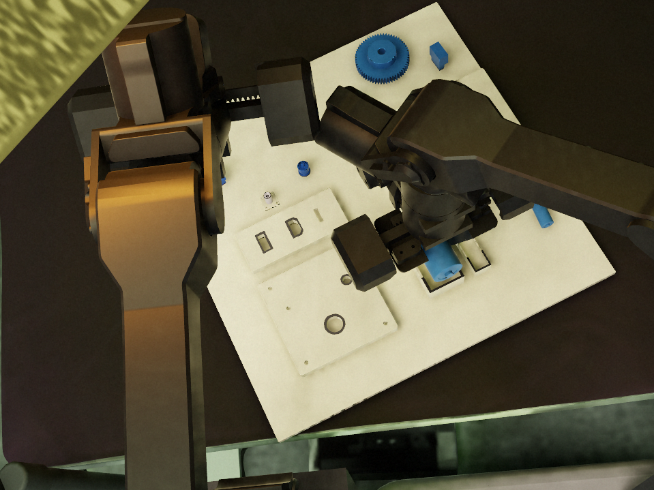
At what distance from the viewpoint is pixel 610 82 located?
1.059 m

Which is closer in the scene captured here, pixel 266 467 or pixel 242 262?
pixel 242 262

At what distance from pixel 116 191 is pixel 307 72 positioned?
0.205 metres

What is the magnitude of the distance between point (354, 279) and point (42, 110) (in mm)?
449

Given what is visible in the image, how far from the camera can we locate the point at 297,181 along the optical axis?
104.7 cm

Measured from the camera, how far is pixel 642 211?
23.42 inches

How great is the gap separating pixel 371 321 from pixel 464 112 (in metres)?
0.339

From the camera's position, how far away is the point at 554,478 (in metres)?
1.434

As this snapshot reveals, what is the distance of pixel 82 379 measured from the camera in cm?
99.4

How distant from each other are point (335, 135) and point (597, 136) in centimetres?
38.8

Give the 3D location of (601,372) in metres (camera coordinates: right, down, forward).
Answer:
(0.272, 0.126, 0.941)

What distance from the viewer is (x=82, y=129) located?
71.5cm

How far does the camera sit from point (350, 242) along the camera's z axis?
853 mm

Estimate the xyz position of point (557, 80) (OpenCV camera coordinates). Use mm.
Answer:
(260, -186, 1067)

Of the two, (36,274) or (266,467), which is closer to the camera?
(36,274)

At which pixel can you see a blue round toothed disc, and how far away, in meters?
(379,63), 1.068 meters

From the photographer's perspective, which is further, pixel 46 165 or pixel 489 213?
pixel 46 165

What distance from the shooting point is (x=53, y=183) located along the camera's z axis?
42.76 inches
